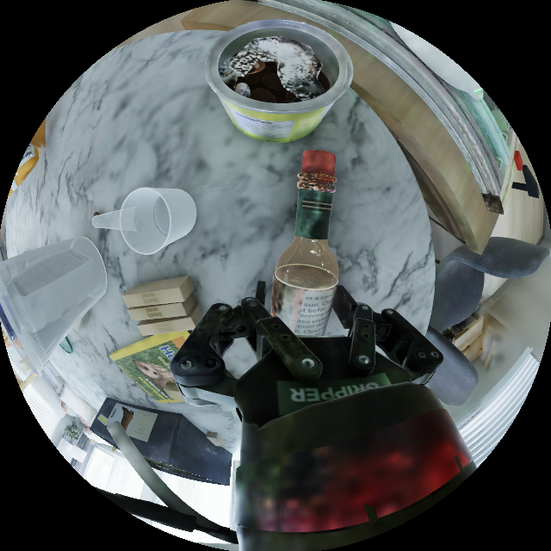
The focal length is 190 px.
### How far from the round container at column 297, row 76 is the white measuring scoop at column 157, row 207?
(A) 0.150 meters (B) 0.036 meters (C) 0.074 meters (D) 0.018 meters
(A)

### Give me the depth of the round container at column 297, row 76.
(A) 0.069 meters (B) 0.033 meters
(A)

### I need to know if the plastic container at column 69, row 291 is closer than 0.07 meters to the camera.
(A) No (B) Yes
(A)

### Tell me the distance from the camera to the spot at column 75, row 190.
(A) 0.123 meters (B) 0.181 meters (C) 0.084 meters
(A)

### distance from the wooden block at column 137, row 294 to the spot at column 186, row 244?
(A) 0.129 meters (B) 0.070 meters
(B)

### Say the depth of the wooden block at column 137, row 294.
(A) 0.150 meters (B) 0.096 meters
(A)

